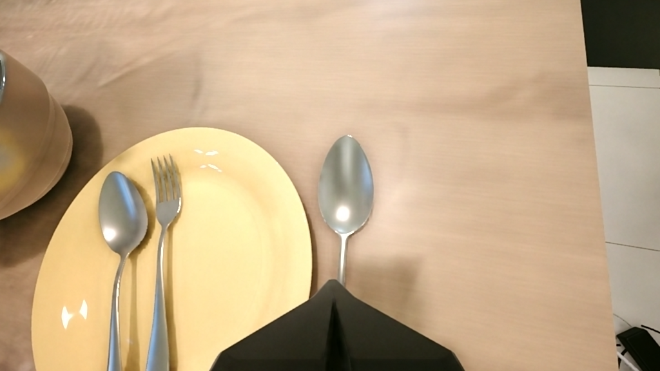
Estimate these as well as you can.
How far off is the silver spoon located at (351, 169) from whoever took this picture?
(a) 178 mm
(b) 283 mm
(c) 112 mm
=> (a)
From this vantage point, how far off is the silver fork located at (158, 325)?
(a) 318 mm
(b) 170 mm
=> (b)
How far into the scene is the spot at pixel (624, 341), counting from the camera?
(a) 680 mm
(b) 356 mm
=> (a)
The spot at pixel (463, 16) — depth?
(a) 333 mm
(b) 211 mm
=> (b)
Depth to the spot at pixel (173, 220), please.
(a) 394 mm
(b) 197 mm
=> (b)
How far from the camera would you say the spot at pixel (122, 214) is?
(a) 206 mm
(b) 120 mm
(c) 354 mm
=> (a)
